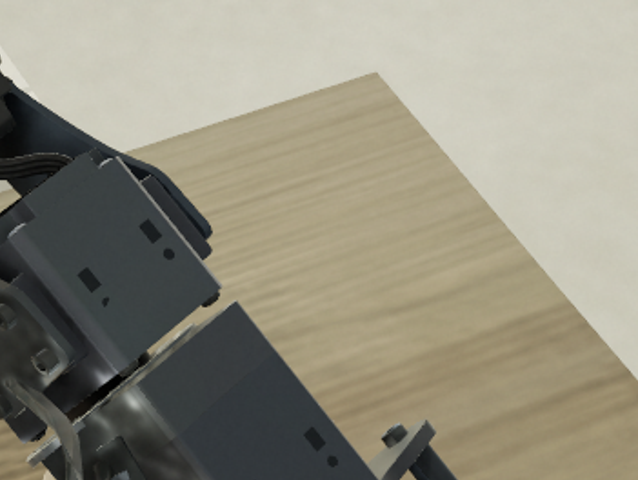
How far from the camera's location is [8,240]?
0.39 m

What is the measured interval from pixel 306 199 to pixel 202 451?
0.28 metres

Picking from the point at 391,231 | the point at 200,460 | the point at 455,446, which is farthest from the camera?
the point at 391,231

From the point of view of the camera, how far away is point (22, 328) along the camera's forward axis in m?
0.39

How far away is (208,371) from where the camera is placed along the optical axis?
0.40 m

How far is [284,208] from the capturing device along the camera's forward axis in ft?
2.19

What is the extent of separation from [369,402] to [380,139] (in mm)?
107

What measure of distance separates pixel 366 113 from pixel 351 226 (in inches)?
1.98

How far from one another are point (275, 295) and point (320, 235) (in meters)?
0.03

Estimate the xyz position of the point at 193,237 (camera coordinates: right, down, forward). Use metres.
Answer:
(-0.022, 0.000, 0.414)

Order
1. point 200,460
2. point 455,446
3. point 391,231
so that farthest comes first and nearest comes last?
point 391,231 > point 455,446 > point 200,460

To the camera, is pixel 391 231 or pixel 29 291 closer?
pixel 29 291

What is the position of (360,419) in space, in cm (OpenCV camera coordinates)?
(1.1, 4.7, 60.9)

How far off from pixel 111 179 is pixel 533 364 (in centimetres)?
24.4

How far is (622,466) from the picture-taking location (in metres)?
0.60

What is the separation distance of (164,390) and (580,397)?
0.24m

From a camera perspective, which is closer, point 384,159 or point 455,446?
point 455,446

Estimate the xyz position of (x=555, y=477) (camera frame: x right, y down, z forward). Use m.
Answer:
(0.061, 0.061, 0.596)

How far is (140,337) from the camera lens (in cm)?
39.6

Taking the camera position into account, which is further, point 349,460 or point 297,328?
point 297,328

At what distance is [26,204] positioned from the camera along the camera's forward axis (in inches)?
15.55

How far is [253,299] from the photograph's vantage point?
64.0 centimetres

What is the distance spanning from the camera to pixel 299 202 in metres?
0.67
